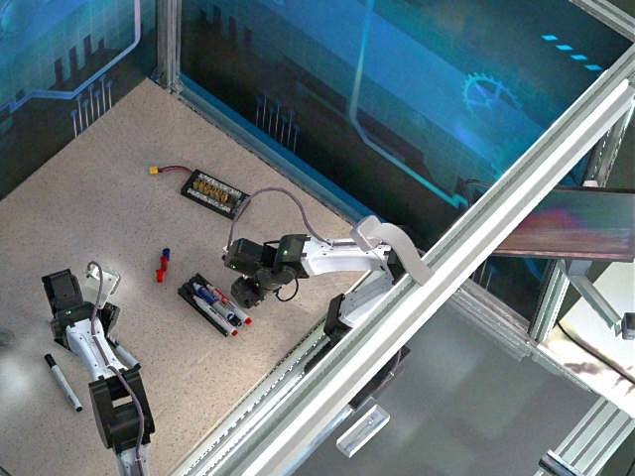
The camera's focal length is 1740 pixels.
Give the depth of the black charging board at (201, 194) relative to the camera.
3.77m
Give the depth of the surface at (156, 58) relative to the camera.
3.94m
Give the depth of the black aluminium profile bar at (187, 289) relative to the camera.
3.63m
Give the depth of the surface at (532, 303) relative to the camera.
3.63m
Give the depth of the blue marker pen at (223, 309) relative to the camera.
3.59m
